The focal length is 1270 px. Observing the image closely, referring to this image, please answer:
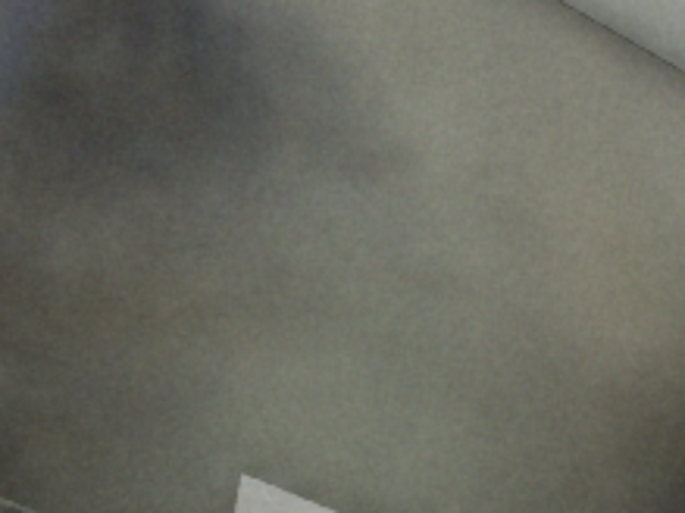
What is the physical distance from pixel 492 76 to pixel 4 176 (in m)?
0.109

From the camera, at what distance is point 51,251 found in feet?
0.536

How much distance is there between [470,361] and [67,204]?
0.065m

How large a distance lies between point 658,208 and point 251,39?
0.087m

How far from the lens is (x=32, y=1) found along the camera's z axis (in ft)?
0.629

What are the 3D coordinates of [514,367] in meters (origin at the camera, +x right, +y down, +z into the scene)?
(0.026, 0.017, 0.197)

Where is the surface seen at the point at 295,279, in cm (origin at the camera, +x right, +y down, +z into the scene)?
(-0.7, 0.3, 18.3)

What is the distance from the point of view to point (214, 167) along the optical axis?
0.189 meters

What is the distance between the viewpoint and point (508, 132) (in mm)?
235

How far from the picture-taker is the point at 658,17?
0.911 feet

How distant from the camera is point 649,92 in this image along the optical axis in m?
0.271

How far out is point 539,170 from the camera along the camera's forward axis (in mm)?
233

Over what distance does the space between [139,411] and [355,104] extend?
0.080m

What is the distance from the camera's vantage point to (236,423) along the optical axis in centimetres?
16.2

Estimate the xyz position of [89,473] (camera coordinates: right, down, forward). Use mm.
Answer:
(-30, 25, 147)

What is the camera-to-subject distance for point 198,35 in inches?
8.08

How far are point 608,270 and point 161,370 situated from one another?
0.313ft
